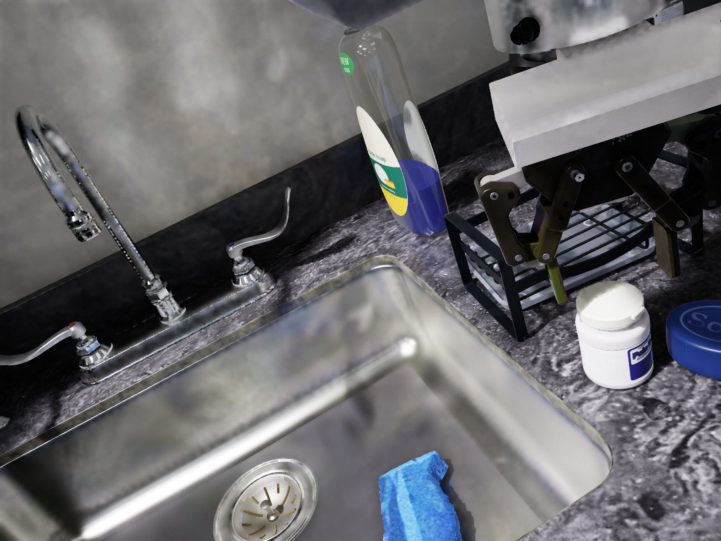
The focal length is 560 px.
The sink strainer at [264, 519] appears at a camera distance of 0.632 m.
The clear dish soap bottle at [404, 127] appears at a camera distance of 0.599 m.
The sink strainer at [264, 519] and the blue sponge at [407, 506] are 0.197 m apart.
The black wire rack at [506, 279] sits 0.442 m from the camera.
